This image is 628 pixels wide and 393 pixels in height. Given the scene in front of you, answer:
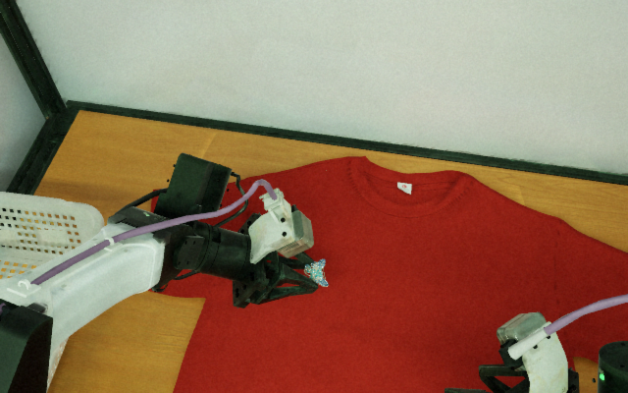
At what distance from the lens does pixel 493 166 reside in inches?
41.18

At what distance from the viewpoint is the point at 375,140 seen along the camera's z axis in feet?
3.60

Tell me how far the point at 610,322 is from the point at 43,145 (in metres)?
0.93

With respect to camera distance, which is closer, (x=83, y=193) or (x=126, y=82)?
(x=83, y=193)

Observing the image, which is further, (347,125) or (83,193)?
(347,125)

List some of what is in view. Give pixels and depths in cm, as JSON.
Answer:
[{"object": "brooch", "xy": [316, 272], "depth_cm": 83.3}]

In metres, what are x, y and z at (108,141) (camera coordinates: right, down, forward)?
(-0.334, -0.088, 1.064)

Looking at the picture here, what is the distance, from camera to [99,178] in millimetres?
1021

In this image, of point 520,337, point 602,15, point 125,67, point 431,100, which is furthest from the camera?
point 125,67

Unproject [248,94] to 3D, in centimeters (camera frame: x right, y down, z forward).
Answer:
(-10.6, -16.5, 106.5)

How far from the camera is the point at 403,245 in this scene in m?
0.94

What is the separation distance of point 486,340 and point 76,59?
0.77 metres

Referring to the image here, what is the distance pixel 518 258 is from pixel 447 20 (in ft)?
1.14

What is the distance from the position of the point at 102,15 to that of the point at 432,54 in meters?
0.49

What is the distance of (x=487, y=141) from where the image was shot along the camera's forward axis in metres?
1.05

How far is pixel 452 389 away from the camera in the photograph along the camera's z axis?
2.127ft

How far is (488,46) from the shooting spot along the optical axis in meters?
0.90

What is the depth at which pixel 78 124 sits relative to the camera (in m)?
1.09
